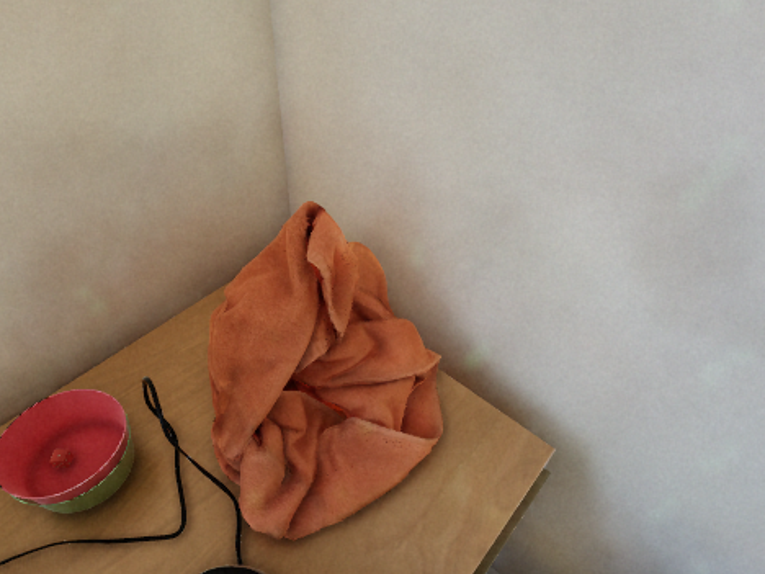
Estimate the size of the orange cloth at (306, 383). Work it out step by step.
True size ≈ 27.3 cm
Edges: (236, 276), (380, 495)
Size in the image = √((380 - 236)² + (495 - 276)²) = 262 px
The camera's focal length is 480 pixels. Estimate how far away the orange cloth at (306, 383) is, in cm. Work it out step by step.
Distance from the camera = focal length × true size / size in the image = 480 × 27.3 / 262 = 50.0 cm
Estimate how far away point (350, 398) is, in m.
0.517
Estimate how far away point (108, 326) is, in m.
0.617
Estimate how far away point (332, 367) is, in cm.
50.7
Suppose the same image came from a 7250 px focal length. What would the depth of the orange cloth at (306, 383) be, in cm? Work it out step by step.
Distance from the camera = focal length × true size / size in the image = 7250 × 27.3 / 262 = 755.4 cm
